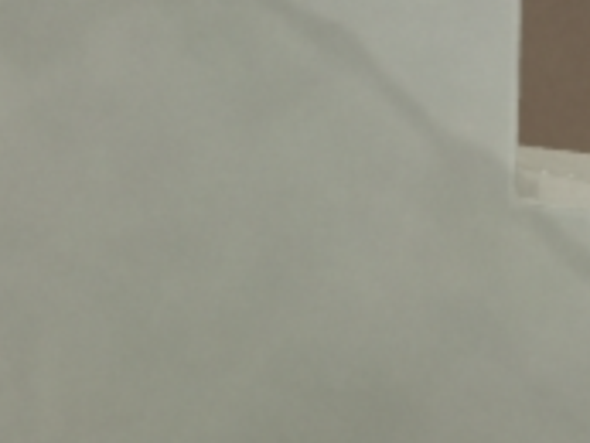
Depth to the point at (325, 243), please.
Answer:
3.9 inches
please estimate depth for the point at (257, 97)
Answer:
3.8 inches
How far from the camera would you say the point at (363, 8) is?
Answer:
3.8 inches
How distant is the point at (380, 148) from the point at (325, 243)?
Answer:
0.3 inches
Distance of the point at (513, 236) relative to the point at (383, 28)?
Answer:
0.6 inches
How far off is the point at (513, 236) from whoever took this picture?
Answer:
3.9 inches
